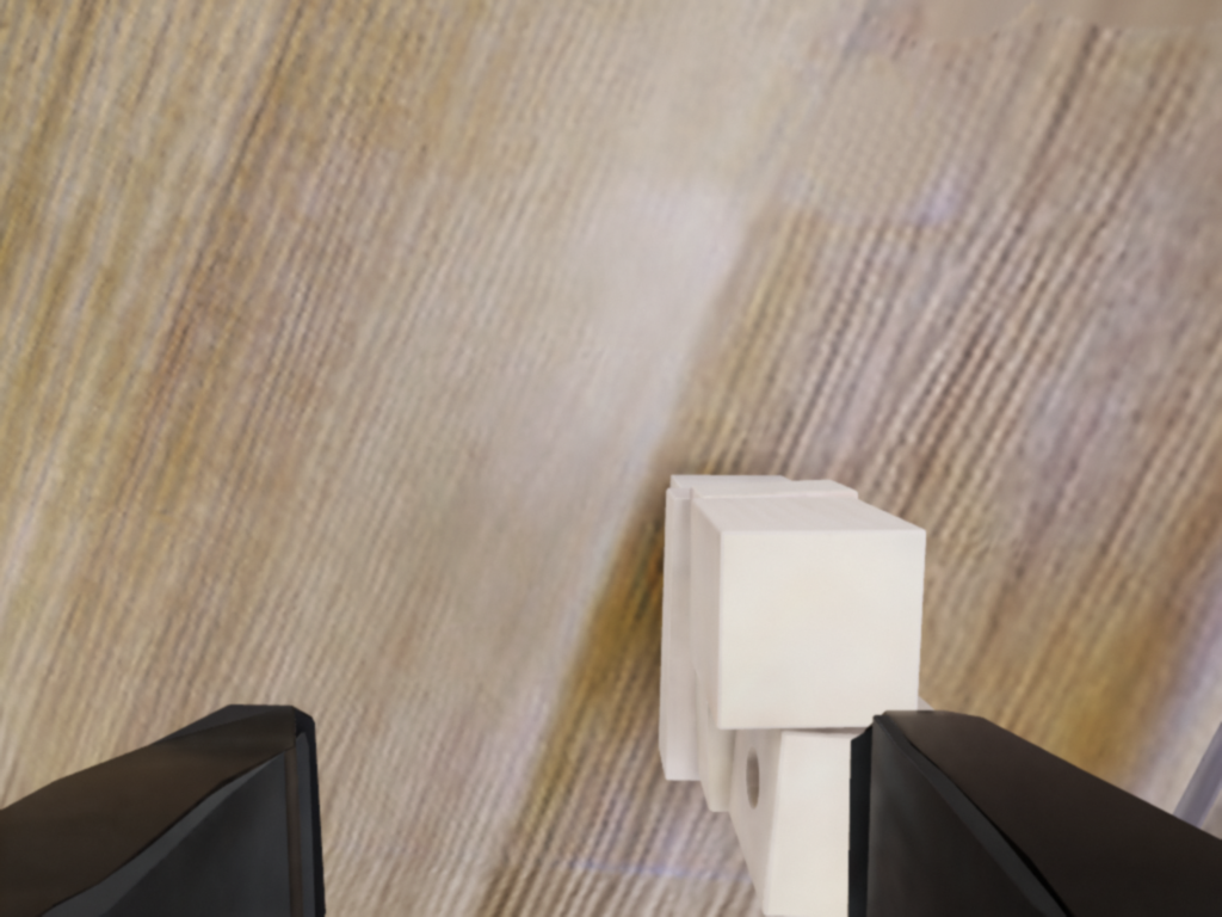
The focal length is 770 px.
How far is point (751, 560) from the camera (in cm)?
11.0
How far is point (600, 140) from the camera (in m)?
0.192
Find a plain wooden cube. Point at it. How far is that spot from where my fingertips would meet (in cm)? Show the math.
Where the fingertips would meet: at (587, 816), depth ≈ 7.5 cm
Plain wooden cube: at (778, 570), depth ≈ 11.0 cm
Ahead = object depth − fingertip depth = 11.0 − 7.5 = 3.5 cm
Right of the fingertips ≈ 2.6 cm
Down from the fingertips ≈ -1.9 cm
Straight-line distance = √(ahead² + right² + down²) = √(3.5² + 2.6² + (-1.9)²) = 4.8 cm
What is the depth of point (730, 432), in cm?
20.1
